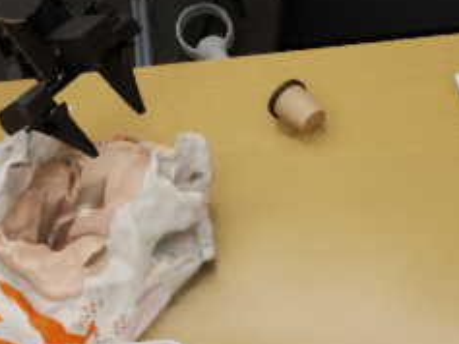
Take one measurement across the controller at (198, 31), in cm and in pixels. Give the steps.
True size ≈ 9.6 cm
Endpoints: (176, 31), (234, 31)
Size in the image = 234 - 176 = 58 px
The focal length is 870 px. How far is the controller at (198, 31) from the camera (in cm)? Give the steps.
Depth = focal length · true size / size in the image = 870 · 9.6 / 58 = 144.0 cm
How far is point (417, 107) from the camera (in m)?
1.001
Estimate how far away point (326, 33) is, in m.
2.587
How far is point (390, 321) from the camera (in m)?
0.820
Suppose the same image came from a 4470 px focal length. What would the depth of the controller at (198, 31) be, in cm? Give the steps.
Depth = focal length · true size / size in the image = 4470 · 9.6 / 58 = 739.9 cm
